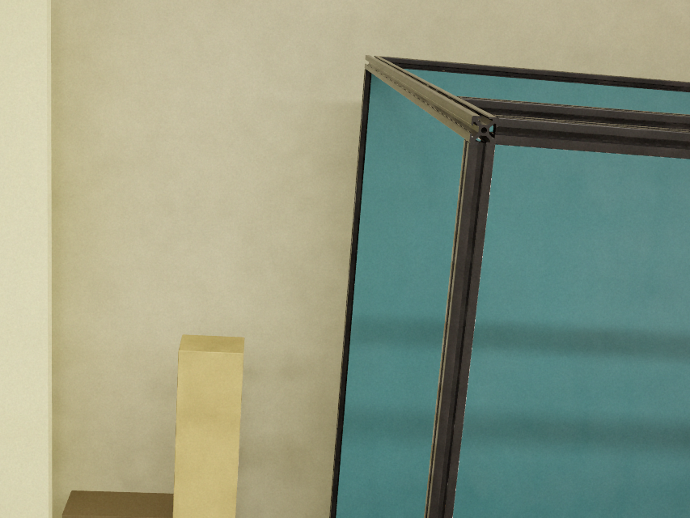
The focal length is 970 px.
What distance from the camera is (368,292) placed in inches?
59.29

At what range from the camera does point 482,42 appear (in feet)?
5.364

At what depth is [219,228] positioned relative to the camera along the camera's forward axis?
66.18 inches

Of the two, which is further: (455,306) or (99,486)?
(99,486)

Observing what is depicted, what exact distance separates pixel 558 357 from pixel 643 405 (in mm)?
172

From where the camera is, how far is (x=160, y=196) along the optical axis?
5.440ft

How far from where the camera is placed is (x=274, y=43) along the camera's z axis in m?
1.607

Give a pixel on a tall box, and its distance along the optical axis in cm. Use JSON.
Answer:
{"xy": [216, 470], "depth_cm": 153.9}

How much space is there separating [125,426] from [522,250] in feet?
2.579

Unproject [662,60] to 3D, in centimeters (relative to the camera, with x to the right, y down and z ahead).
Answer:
(54.1, -33.9, 166.8)

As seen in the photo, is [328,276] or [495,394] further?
[328,276]

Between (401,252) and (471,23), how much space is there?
0.423 metres

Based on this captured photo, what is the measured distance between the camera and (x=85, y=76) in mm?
1596

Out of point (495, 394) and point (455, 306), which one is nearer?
point (455, 306)

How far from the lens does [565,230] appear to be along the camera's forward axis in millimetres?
1504

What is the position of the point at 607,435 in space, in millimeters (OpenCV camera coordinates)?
(431, 290, 1604)

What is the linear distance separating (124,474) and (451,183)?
32.55 inches

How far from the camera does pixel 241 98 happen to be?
1626 millimetres
